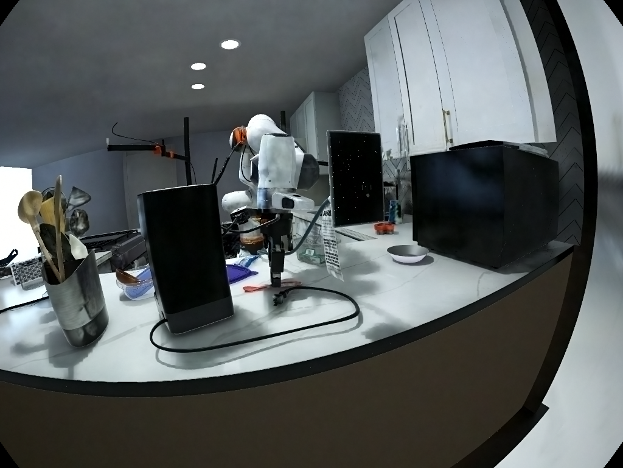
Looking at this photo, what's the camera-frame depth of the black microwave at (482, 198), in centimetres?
Roughly 57.4 cm from the viewpoint.
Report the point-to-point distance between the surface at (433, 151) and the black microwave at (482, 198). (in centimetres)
Just about 59.3 cm.
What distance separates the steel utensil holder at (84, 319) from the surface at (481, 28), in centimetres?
Close to 146.5 cm.
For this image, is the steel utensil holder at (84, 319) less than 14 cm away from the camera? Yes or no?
no
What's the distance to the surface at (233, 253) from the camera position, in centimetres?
The depth is 136.1 cm.
